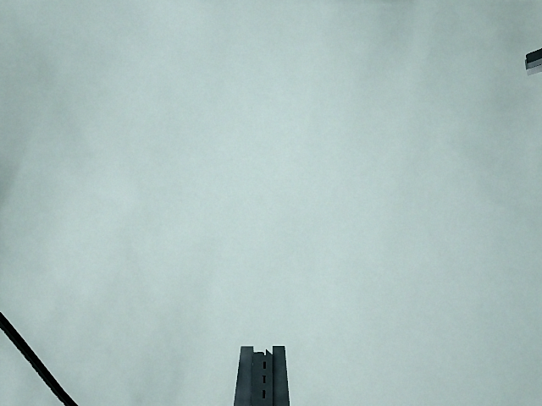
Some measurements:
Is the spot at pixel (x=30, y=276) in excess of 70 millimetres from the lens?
Yes
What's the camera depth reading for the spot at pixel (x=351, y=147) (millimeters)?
240 millimetres
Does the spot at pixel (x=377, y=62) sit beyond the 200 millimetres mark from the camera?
Yes
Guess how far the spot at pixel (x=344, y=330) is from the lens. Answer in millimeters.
230 millimetres
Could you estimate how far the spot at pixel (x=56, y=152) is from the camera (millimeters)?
165 millimetres
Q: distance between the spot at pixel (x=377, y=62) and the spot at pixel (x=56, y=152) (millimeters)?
205 millimetres
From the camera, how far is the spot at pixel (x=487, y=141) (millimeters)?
302 millimetres
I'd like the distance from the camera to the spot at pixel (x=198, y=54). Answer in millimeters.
197 millimetres
